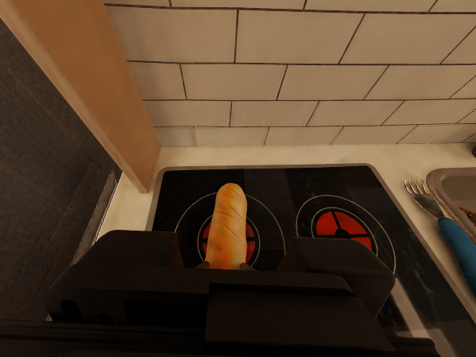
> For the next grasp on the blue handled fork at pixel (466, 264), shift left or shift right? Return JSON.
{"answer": "right"}
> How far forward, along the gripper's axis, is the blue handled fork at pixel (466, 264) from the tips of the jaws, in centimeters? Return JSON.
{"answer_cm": 1.1}
